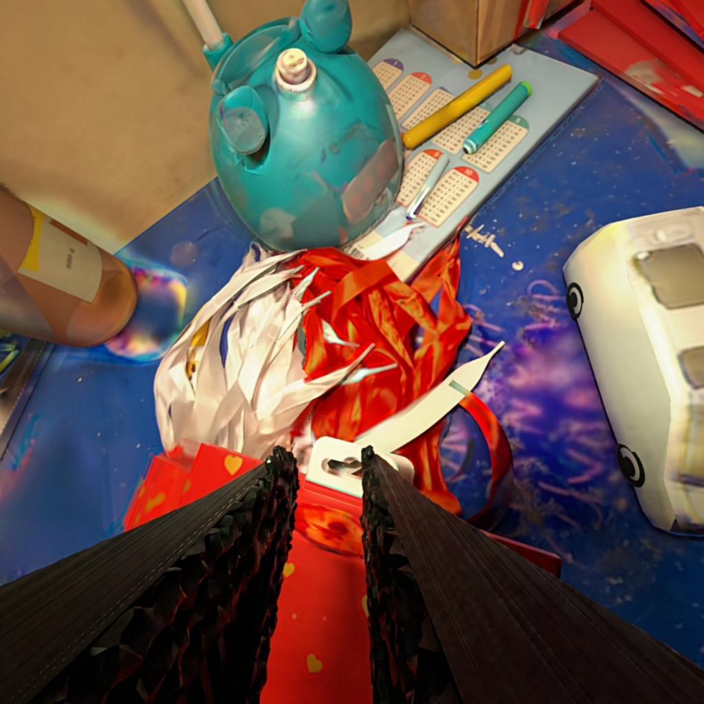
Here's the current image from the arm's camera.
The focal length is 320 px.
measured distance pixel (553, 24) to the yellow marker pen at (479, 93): 5 inches
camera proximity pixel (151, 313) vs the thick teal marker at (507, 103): the thick teal marker at (507, 103)
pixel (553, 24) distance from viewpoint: 11 inches
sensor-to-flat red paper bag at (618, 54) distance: 10 inches
